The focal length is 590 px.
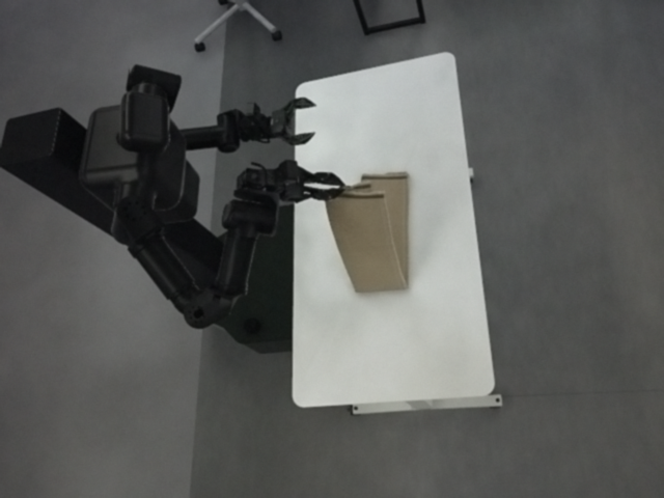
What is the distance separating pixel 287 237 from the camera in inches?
99.09

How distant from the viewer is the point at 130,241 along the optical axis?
151.9 centimetres

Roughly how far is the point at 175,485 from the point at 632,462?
185.3 cm

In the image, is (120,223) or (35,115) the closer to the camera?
(120,223)

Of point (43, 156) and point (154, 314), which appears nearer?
point (43, 156)

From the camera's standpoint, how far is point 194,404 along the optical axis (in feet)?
8.879

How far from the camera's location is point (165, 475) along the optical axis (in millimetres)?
2615

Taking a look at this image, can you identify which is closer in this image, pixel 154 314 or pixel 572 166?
pixel 572 166

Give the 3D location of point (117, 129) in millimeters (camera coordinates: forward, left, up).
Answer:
(1561, 570, 319)

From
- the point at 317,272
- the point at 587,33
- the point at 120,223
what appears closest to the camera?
the point at 120,223

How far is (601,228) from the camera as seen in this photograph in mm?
2479

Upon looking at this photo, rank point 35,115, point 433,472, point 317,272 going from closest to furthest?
point 35,115
point 317,272
point 433,472

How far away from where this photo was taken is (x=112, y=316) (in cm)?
302.1

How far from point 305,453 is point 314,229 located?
106.2 cm

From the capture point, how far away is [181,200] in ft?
5.658

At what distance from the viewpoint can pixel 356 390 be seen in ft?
5.638

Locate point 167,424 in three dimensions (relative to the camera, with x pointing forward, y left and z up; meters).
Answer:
(2.705, 0.758, -0.810)

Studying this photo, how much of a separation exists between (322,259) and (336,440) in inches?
37.14

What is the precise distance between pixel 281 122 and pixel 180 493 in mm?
1697

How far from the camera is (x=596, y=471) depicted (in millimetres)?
2149

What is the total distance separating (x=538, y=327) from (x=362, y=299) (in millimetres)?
964

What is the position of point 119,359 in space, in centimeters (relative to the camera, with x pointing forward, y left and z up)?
(291.2, 105.2, -54.8)

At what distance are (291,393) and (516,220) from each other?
1257 mm
